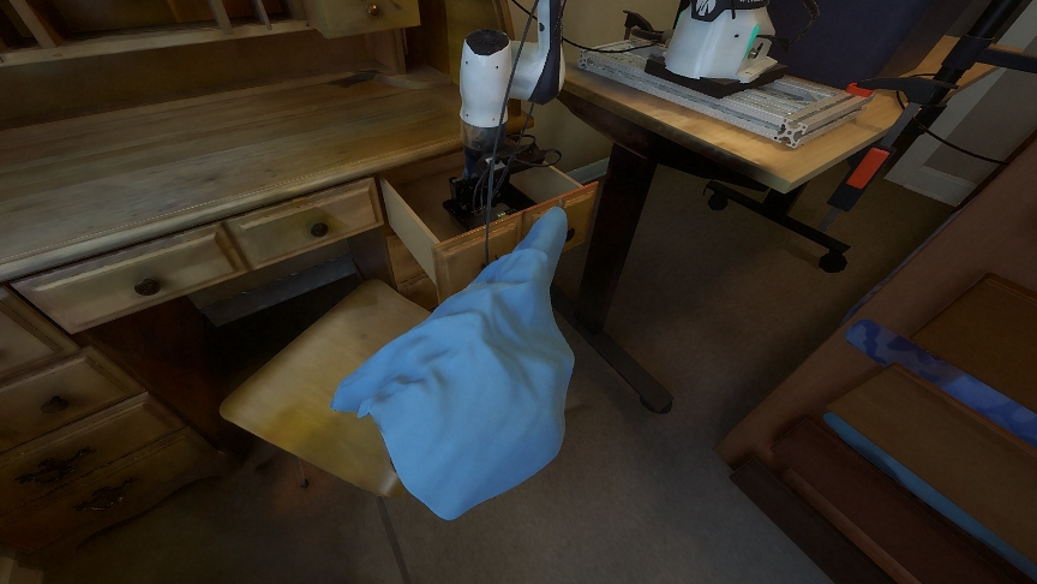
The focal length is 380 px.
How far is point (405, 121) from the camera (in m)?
0.838
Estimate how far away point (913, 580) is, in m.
0.776
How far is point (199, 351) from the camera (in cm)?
110.8
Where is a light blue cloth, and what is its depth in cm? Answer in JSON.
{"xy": [457, 424], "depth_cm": 30.1}
